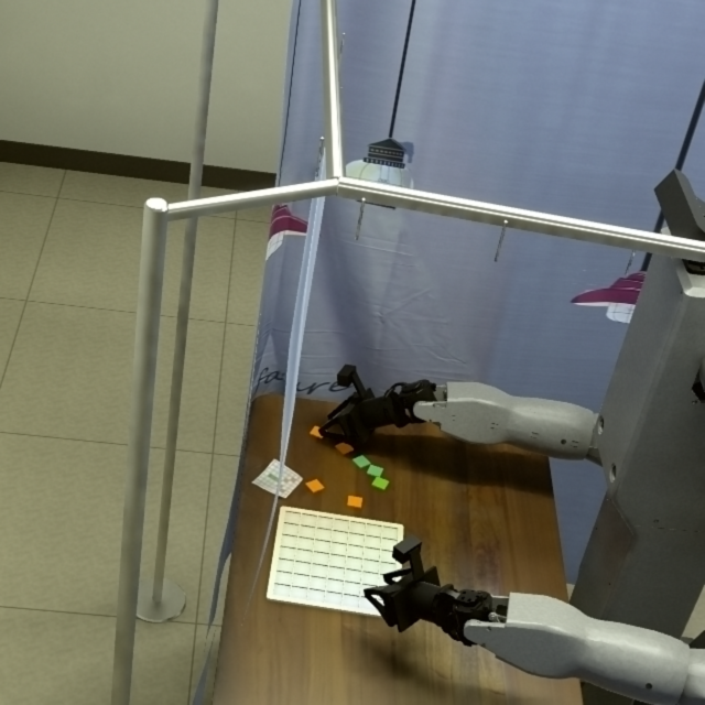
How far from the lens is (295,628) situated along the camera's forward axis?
7.344 feet

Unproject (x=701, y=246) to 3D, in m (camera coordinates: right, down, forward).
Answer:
(0.337, -0.103, 1.304)

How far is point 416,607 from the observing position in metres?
2.100

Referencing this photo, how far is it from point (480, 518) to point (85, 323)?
1.866 m

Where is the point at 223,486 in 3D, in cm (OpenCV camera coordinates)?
(-34.0, 35.2, 355.4)

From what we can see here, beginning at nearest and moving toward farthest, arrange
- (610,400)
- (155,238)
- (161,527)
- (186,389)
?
(155,238)
(610,400)
(161,527)
(186,389)

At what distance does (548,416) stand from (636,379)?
1.175ft

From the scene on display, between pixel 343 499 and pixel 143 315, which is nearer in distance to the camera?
pixel 143 315

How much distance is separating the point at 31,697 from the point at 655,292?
1.674m

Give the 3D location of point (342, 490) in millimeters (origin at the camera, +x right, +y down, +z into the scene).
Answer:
(-20, 258, 2520)

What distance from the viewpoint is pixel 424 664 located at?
2.218 metres

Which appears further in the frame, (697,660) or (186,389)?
(186,389)

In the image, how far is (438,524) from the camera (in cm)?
248.6

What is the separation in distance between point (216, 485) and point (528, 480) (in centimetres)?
116.9

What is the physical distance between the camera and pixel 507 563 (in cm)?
243.3

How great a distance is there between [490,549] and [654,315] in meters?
0.601

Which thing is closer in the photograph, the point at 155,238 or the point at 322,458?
the point at 155,238

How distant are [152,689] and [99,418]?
3.042 feet

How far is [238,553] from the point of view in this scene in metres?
2.353

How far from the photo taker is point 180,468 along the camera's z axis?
3582 mm

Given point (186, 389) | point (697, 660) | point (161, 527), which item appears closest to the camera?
point (697, 660)

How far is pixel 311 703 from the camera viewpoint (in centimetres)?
212.2

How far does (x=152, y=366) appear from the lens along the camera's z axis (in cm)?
131.4
